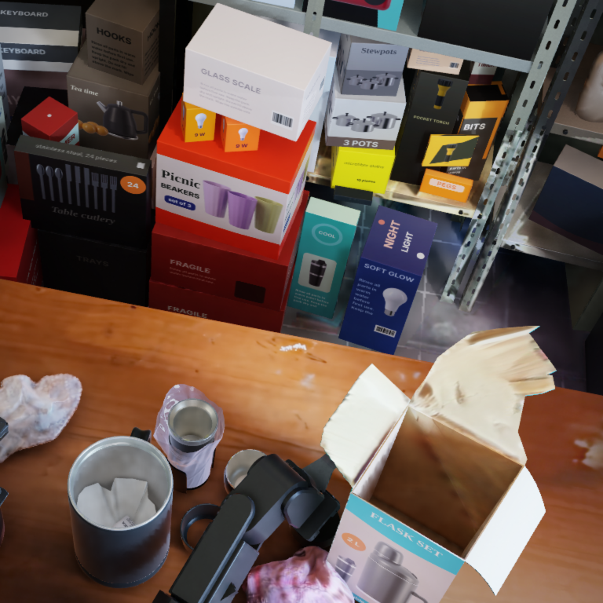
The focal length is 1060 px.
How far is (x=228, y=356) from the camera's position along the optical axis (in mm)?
1707

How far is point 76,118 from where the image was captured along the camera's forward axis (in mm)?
2642

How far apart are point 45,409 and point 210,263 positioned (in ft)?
3.832

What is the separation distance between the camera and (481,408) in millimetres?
1389

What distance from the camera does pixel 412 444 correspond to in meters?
1.434

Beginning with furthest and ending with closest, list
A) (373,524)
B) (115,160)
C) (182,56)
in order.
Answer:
(182,56) > (115,160) > (373,524)

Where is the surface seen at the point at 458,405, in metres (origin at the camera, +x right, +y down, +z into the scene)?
(0.206, 0.136, 1.386)

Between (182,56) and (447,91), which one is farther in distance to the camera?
(182,56)

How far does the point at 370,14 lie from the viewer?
2.350 m

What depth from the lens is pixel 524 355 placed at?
4.873 feet

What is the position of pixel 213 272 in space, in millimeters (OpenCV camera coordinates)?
(-224, -75, 2684)

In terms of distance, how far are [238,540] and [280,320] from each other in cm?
150.3

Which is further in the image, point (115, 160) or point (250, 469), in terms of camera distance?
point (115, 160)

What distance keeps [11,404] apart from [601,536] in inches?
35.41

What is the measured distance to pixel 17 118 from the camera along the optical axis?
277.2cm

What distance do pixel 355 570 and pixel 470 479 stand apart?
0.199 m

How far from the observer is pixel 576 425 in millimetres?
1713
